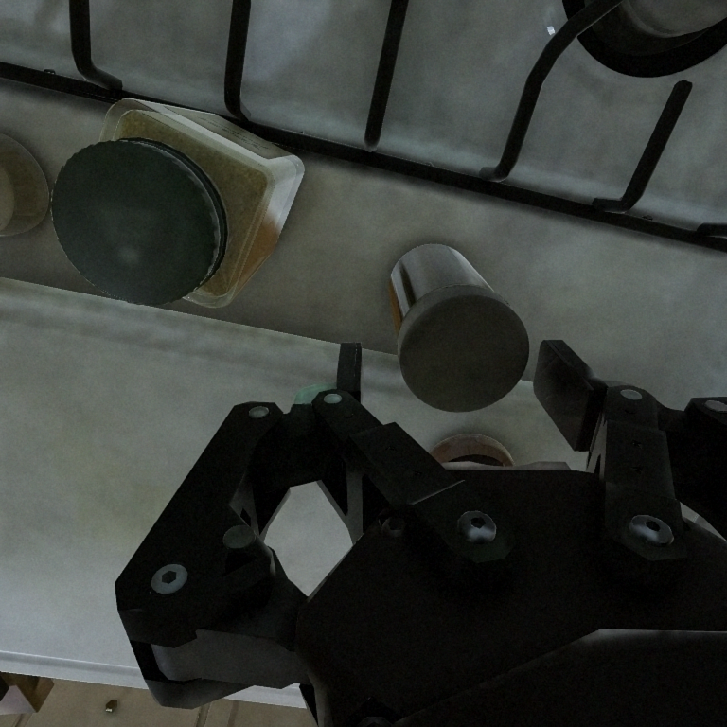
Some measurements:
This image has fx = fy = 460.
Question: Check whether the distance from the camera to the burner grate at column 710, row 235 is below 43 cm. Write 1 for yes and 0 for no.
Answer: 1

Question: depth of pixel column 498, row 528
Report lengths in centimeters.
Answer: 7.5 cm

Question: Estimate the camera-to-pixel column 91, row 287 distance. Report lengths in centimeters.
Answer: 24.2 cm

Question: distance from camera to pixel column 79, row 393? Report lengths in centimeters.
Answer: 22.2 cm

